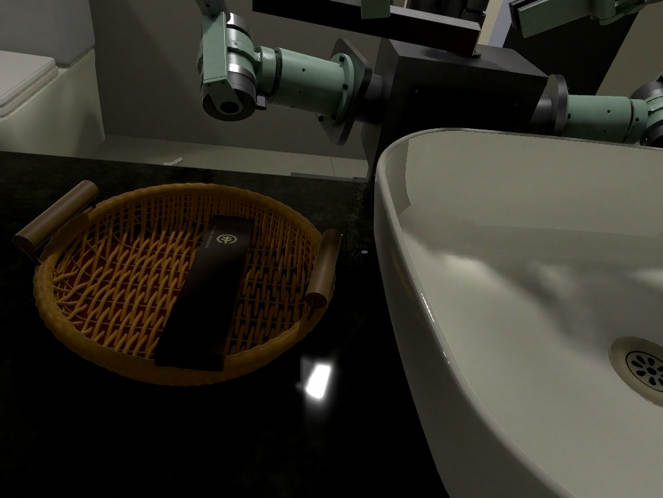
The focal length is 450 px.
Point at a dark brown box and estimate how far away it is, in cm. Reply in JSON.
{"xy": [218, 266], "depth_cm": 34.1}
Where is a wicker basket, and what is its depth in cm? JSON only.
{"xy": [124, 290], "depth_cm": 35.3}
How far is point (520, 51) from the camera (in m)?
1.541
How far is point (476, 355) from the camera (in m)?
0.310
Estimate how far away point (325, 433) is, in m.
0.293
